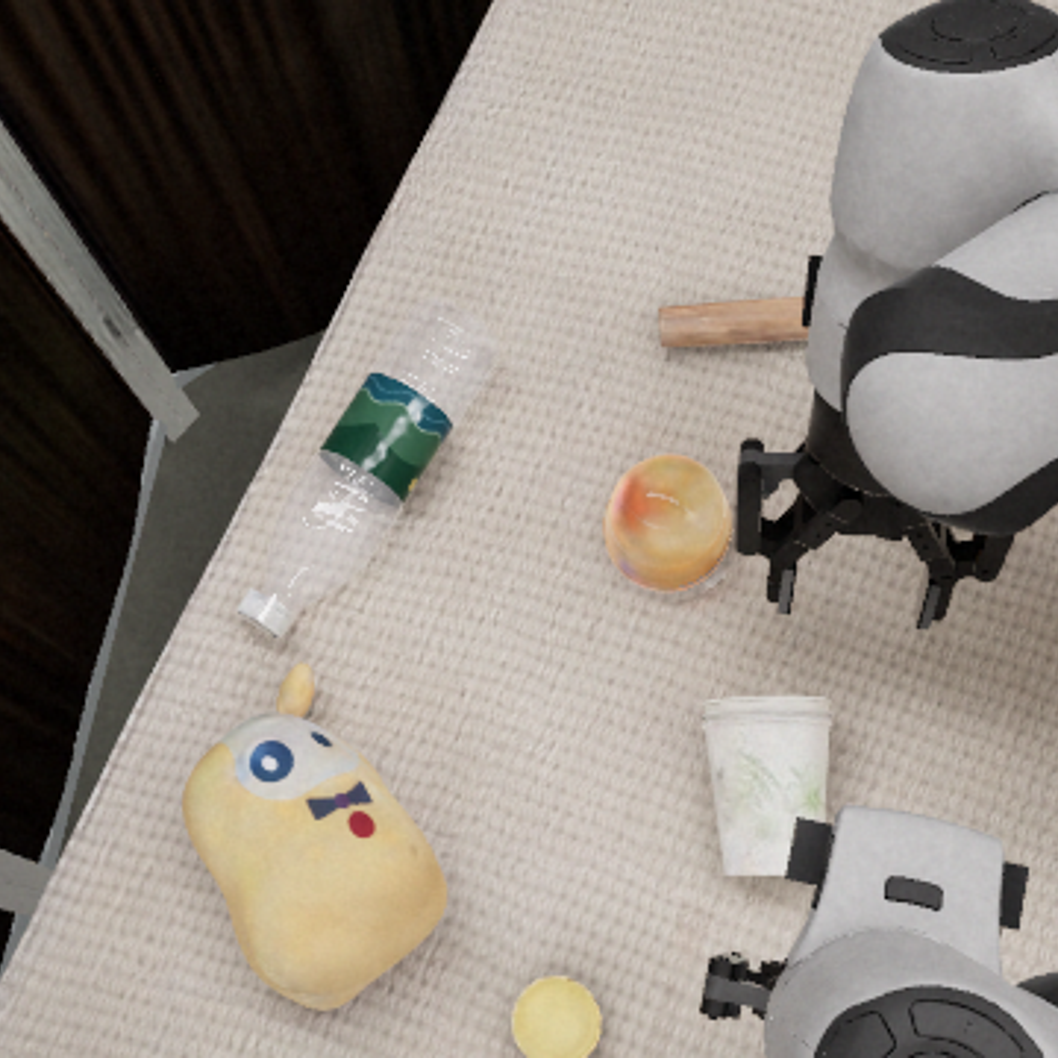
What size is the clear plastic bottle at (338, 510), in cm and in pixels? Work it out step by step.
Physical size ≈ 22.0 cm
Edges: (264, 624), (470, 311)
Size in pixels = √((470 − 264)² + (624 − 311)²) = 375 px
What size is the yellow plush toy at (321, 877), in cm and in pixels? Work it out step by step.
Physical size ≈ 15.2 cm
Edges: (223, 734), (384, 970)
Size in pixels = √((384 − 223)² + (970 − 734)²) = 286 px
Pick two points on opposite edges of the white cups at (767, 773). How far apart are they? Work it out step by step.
Physical size ≈ 8.3 cm
Edges: (767, 717), (767, 875)
Size in pixels = 875 − 717 = 158 px
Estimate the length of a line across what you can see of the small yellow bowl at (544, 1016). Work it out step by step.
Physical size ≈ 4.7 cm
Edges: (511, 1016), (598, 1016)
Size in pixels = 598 − 511 = 87 px
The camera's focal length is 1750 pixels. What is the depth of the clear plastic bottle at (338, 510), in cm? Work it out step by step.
Depth = focal length × physical size / size in pixels = 1750 × 22.0 / 375 = 102.7 cm
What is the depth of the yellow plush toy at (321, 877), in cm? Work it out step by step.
Depth = focal length × physical size / size in pixels = 1750 × 15.2 / 286 = 93.0 cm
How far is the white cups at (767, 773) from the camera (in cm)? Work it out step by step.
Depth = focal length × physical size / size in pixels = 1750 × 8.3 / 158 = 91.9 cm
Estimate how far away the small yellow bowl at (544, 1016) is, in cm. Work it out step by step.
Depth = focal length × physical size / size in pixels = 1750 × 4.7 / 87 = 94.5 cm
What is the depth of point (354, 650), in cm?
104.4
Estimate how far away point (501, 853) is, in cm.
99.6
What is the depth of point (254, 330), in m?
1.754
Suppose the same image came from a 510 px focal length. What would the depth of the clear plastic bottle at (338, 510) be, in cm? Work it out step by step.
Depth = focal length × physical size / size in pixels = 510 × 22.0 / 375 = 29.9 cm
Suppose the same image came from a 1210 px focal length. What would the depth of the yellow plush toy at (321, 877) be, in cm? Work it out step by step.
Depth = focal length × physical size / size in pixels = 1210 × 15.2 / 286 = 64.3 cm
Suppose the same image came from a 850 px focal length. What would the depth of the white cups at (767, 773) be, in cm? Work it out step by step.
Depth = focal length × physical size / size in pixels = 850 × 8.3 / 158 = 44.7 cm
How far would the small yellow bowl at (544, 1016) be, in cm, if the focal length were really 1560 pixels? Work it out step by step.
Depth = focal length × physical size / size in pixels = 1560 × 4.7 / 87 = 84.3 cm
